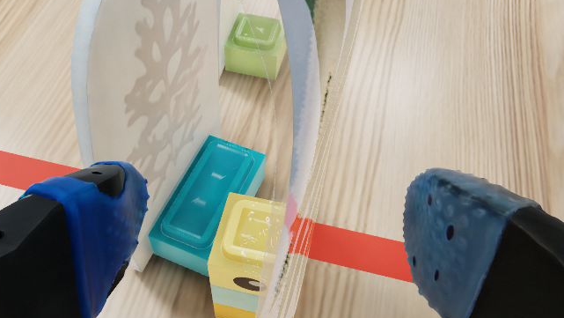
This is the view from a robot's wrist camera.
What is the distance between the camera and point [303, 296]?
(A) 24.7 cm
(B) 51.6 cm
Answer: (A)
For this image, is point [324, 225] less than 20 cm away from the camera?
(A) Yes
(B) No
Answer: (B)
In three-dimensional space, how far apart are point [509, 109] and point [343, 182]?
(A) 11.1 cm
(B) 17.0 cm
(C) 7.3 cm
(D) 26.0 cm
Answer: (A)
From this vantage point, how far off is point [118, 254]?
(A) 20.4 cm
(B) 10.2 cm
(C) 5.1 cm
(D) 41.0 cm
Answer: (B)
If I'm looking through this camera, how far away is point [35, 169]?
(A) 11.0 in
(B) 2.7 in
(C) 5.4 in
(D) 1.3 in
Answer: (A)
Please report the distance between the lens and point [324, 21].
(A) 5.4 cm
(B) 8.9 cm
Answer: (B)
